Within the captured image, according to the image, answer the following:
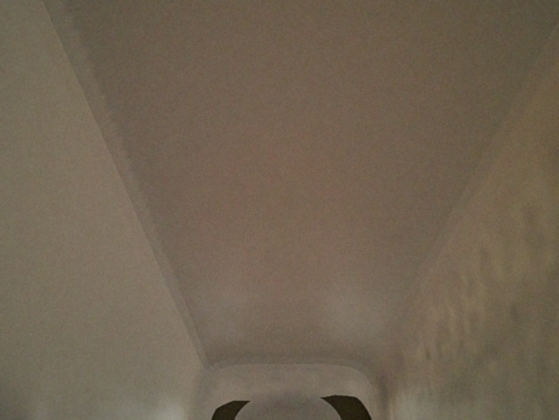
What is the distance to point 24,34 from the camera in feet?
0.139

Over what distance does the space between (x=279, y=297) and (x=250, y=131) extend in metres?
0.056

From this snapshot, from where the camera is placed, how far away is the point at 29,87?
0.145 feet

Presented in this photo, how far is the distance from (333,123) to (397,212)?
0.081 ft

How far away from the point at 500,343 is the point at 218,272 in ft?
0.186

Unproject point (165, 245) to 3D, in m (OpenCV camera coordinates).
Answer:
(-0.022, 0.007, 0.083)

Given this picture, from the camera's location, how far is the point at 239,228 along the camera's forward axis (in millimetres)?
83

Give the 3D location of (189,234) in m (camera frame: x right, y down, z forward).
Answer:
(-0.017, 0.005, 0.083)

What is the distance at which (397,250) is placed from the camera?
8.7 cm

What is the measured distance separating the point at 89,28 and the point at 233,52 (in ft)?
0.053

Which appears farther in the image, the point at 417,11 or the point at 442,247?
the point at 442,247

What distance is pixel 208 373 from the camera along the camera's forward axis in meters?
0.138

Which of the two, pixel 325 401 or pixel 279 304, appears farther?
pixel 325 401

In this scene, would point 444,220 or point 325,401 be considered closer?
point 444,220

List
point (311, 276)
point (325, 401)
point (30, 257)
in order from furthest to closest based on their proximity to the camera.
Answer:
point (325, 401) > point (311, 276) > point (30, 257)

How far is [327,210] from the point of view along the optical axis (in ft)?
0.256

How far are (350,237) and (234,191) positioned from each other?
2.6 cm

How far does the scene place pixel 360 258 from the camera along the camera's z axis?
9.1 cm

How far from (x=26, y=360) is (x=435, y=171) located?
0.060m

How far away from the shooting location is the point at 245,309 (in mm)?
113

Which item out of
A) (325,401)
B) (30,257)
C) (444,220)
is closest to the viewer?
(30,257)

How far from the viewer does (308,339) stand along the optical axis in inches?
5.14

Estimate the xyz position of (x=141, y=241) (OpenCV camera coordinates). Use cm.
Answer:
(-2.4, 0.6, 7.6)
